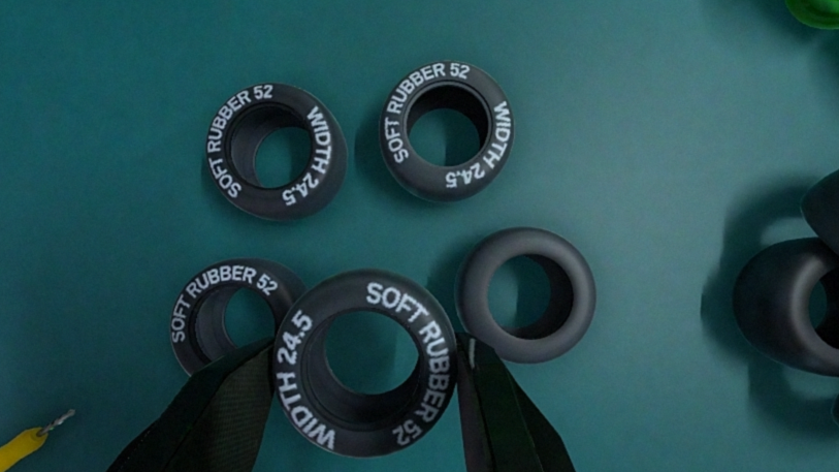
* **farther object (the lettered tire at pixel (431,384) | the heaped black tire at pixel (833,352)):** heaped black tire
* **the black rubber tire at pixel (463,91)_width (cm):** 5
